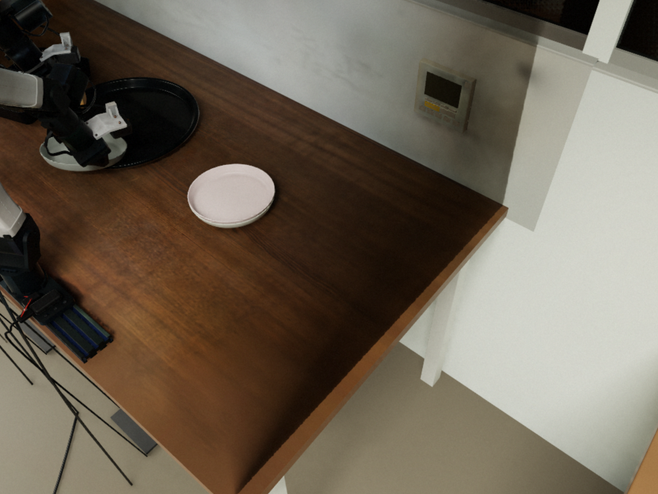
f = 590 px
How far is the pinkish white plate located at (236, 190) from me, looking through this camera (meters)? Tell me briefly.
Roughly 1.29 meters.
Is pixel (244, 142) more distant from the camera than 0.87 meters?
Yes.
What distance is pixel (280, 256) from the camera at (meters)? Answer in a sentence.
It's about 1.17 meters away.
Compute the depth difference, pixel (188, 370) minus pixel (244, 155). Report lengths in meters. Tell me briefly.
-0.37 meters.
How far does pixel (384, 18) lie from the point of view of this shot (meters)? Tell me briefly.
Roughly 1.18 meters from the viewpoint.
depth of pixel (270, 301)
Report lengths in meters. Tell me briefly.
About 1.10 meters.
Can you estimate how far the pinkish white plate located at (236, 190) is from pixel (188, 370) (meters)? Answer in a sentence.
It's about 0.43 meters.
